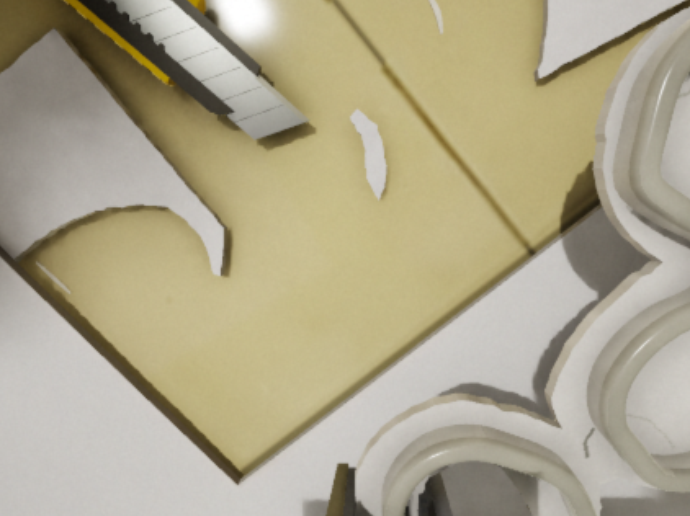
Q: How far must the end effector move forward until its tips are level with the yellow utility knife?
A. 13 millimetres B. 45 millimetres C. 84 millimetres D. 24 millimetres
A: B
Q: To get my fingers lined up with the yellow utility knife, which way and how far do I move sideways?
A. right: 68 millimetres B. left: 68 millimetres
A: B
